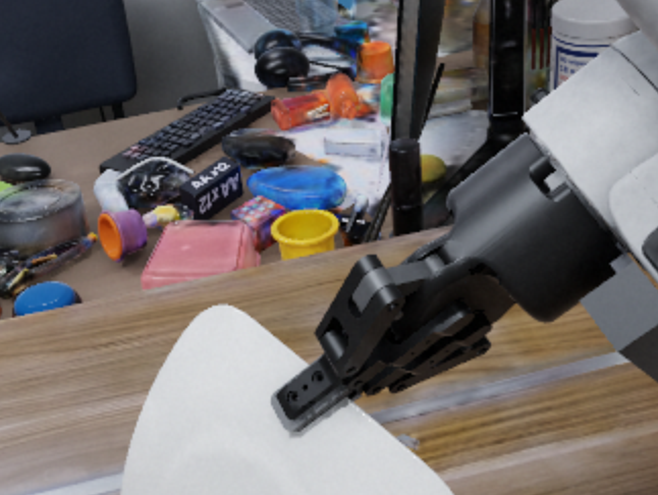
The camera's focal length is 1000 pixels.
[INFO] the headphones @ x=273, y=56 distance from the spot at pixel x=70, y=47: 555mm
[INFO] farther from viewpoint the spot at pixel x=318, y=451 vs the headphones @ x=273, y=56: the headphones @ x=273, y=56
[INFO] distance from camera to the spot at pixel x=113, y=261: 1322mm
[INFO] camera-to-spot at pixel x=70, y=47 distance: 2094mm
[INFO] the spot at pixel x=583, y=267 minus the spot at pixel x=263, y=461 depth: -67mm
